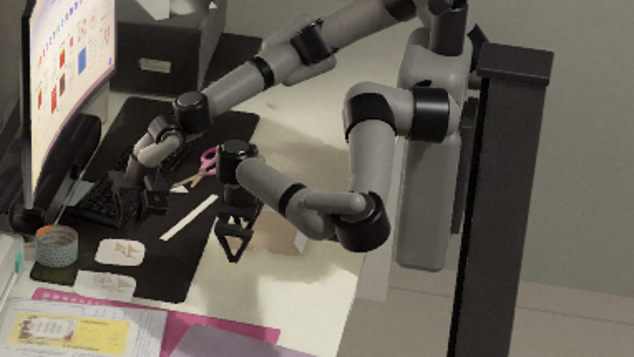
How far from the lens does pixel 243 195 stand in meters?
4.119

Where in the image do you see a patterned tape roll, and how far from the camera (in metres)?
(65, 241), 4.367 metres

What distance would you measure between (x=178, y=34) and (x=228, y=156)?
2.982 feet

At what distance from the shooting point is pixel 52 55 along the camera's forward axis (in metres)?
4.332

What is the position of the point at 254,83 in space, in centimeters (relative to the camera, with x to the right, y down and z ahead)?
(-11.4, -17.3, 435.3)

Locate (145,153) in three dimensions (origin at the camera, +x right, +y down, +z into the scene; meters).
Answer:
(-0.310, -0.045, 4.290)

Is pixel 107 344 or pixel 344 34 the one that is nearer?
pixel 107 344

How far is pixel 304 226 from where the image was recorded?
3861 mm

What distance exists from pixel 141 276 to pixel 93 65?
51.7cm

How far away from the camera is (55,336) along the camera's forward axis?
4104 millimetres

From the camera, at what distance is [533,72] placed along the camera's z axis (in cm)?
409.9

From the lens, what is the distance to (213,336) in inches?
162.45

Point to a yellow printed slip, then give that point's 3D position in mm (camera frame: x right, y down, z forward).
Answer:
[107, 337], at (-364, 276, 4117)

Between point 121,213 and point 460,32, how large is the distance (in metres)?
0.717

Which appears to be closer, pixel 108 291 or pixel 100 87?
pixel 108 291

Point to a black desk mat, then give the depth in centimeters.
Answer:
[151,276], 430.9 centimeters

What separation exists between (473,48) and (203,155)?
2.258 feet

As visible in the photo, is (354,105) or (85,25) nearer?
(354,105)

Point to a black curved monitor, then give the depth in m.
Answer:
(77, 30), 4.488 m

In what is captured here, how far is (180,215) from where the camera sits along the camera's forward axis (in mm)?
4509

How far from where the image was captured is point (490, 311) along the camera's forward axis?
14.214 ft
